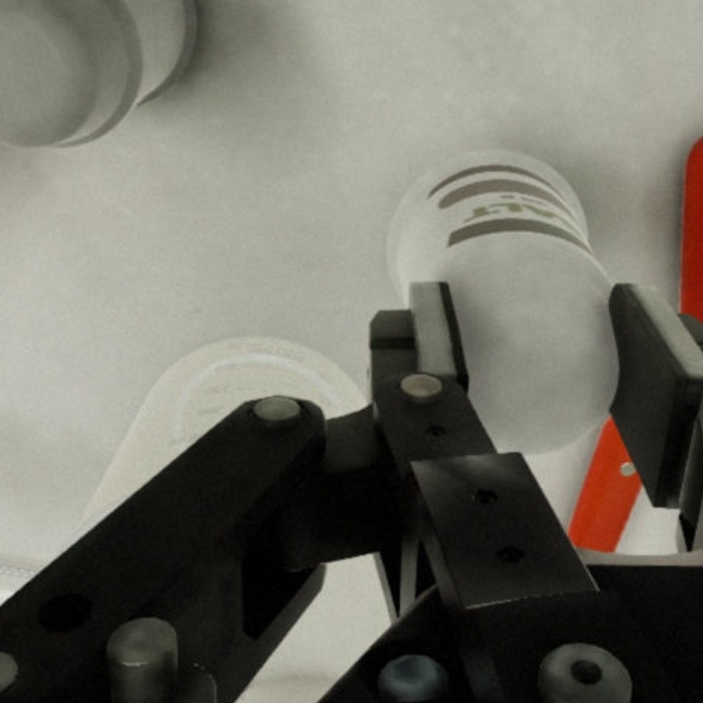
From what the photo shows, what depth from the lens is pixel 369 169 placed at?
0.254 meters

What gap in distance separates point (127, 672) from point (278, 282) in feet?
0.630

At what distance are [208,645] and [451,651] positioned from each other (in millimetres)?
31

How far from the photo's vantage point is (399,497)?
109 mm

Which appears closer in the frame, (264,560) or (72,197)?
(264,560)

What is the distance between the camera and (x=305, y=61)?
242mm

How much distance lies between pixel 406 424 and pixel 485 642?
45 mm

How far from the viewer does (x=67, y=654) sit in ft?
0.273

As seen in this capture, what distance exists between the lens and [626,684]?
69 mm

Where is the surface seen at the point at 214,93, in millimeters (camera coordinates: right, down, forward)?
(-35, -65, 245)

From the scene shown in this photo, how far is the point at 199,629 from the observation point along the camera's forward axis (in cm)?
10.1

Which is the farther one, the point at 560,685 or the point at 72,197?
the point at 72,197

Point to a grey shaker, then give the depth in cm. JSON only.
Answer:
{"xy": [52, 20], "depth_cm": 17.1}

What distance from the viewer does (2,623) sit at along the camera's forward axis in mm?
87

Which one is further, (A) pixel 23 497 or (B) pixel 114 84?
(A) pixel 23 497

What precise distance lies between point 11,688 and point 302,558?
47 mm

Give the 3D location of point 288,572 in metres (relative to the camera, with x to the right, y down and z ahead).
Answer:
(-0.008, 0.028, 0.124)

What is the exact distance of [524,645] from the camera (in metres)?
0.074
